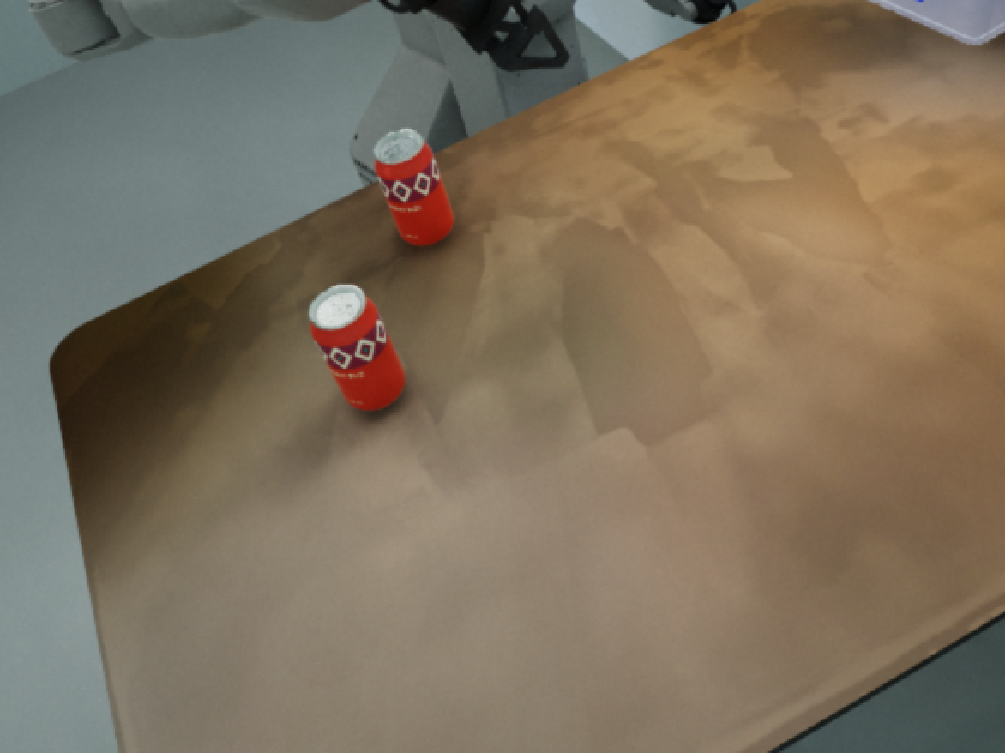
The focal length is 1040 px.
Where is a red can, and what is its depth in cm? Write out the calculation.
Pixel: (407, 196)
Opposite edges: (392, 132), (434, 243)
Size in pixels = √((434 − 392)² + (243 − 132)²) = 119 px
True size ≈ 12.9 cm
Depth = focal length × true size ÷ size in pixels = 1040 × 12.9 ÷ 119 = 112.7 cm
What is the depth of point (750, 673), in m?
0.762
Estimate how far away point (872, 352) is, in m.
0.932
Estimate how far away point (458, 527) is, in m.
0.906
